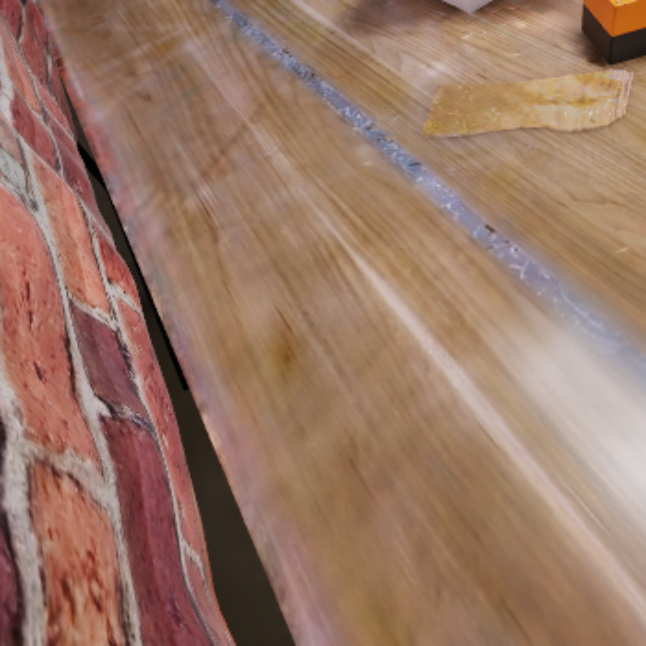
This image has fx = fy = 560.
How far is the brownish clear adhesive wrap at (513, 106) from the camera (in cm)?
53.5
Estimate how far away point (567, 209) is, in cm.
46.9
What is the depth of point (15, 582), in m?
0.172
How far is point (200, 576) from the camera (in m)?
0.341
